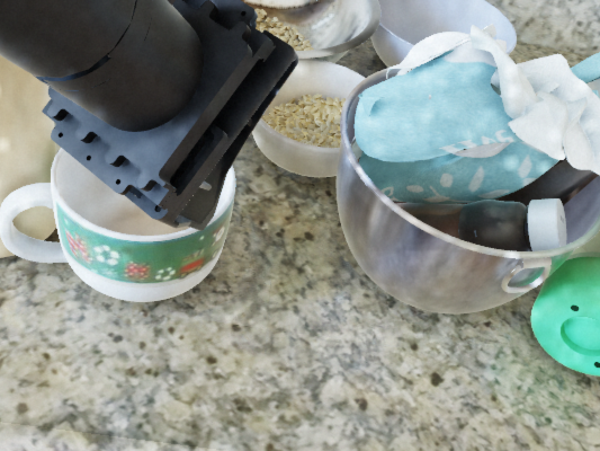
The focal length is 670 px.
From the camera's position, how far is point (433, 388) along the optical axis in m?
0.48

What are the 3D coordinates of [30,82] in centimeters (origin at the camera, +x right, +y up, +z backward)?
(-16.1, 8.6, -40.5)

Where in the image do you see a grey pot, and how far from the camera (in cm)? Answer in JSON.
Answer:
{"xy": [376, 245], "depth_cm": 45.2}

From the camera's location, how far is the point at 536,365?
1.667 feet

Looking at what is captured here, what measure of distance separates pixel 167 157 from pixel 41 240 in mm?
233

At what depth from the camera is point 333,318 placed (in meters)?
0.50

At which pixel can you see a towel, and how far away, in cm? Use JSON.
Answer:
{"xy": [454, 133], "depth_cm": 41.5}

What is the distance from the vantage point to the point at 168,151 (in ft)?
0.94

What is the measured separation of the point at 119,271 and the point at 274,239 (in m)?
0.15

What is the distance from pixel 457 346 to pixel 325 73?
0.927 feet

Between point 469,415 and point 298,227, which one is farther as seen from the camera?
point 298,227

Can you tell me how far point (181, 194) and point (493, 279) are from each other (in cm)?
22.6

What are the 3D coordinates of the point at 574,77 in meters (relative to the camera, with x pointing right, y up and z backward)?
(0.179, 0.096, -0.435)

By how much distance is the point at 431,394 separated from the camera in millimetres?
474

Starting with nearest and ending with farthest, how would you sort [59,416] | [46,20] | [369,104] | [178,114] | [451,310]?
1. [46,20]
2. [178,114]
3. [59,416]
4. [369,104]
5. [451,310]

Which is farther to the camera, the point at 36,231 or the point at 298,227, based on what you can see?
the point at 298,227

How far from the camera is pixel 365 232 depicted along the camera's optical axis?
45.6 centimetres

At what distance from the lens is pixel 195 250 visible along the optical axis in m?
0.43

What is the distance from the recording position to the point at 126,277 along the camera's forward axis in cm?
43.1
